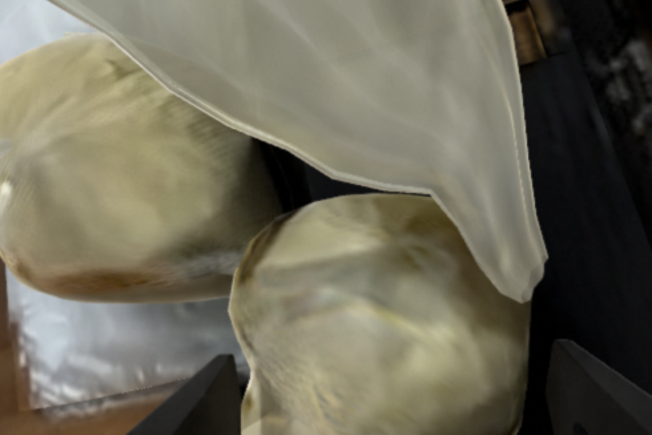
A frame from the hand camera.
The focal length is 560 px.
- Gripper needs to go left or right to reach the point at (571, 121)? Tell me briefly.
- Right, that's it.
- Is the point at (253, 273) at a distance of less than 80 mm from the tips of the gripper fingers? (yes/no)
- Yes.
- Does the TCP fall short of the point at (65, 27) after 45 mm along its heading? (yes/no)
- Yes.
- The point at (65, 27) sideways from the fingers: how far? Tell me briefly.
- Close to 106 mm to the left.
- The point at (571, 121) — how far ahead of the fingertips along the approach axis? Tell me briefly.
- 56 mm along the approach axis.
